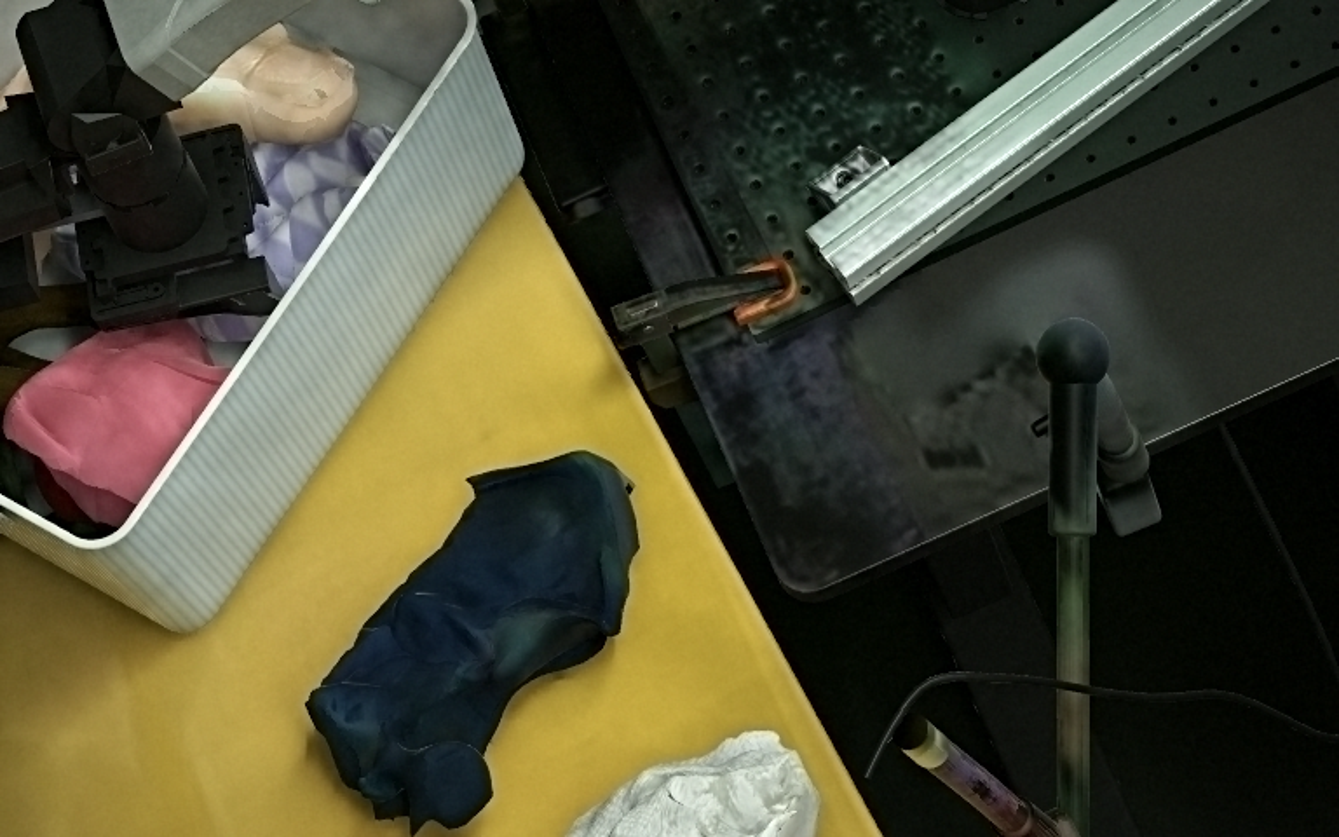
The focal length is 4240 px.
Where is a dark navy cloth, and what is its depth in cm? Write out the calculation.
Pixel: (410, 670)
Endpoints: (367, 798), (610, 462)
Span in pixels = √((610 − 367)² + (798 − 462)²) = 415 px
Real span ≈ 23.1 cm
Distance from the camera = focal length × real span / span in pixels = 4240 × 23.1 / 415 = 236.0 cm
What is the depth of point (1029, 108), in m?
2.392
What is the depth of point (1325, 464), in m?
3.129
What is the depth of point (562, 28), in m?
2.529
